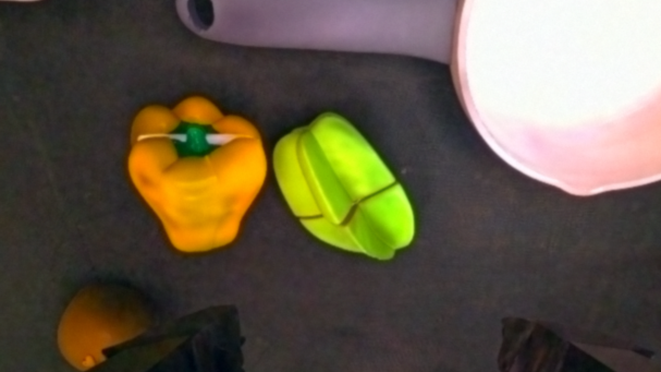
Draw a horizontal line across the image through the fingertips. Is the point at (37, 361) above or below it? The point at (37, 361) appears below the fingertips in the image.
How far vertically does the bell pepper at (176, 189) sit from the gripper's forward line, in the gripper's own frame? It's 2.8 cm up.
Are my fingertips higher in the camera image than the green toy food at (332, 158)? No.
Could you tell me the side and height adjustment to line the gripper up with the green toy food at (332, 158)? 1.1 cm left and 3.5 cm up, roughly.
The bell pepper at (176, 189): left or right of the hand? Left, no doubt.
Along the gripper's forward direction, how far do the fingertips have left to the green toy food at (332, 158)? Estimated 5.9 cm.
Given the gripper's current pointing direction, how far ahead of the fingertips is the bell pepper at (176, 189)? The bell pepper at (176, 189) is 3.7 cm ahead.
